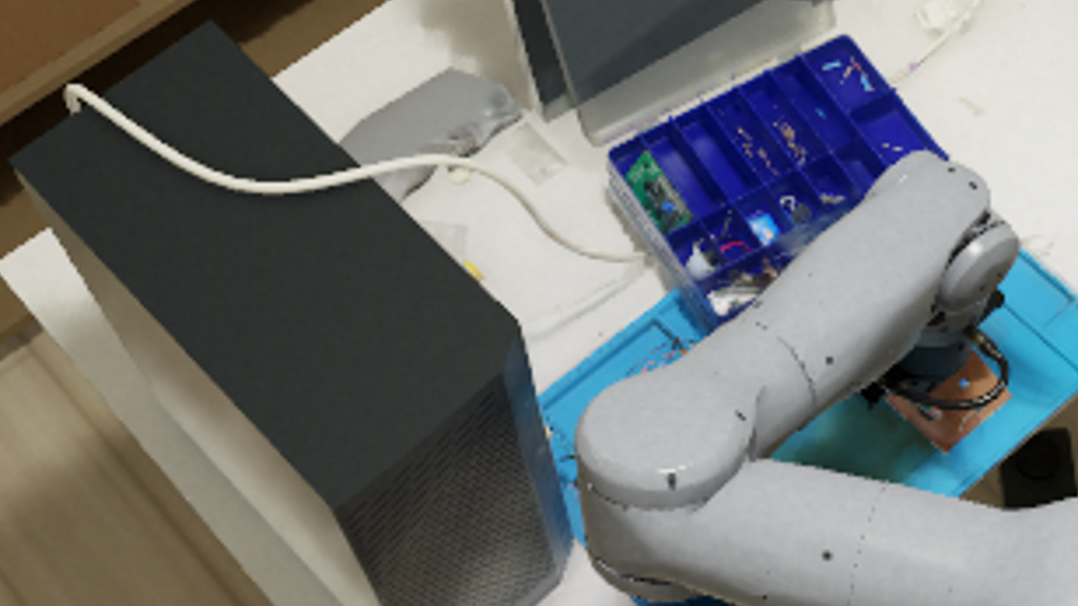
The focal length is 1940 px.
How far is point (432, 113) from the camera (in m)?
1.722
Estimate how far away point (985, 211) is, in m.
1.310
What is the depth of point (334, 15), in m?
2.719
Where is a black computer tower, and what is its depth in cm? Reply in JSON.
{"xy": [393, 355], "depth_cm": 123.5}
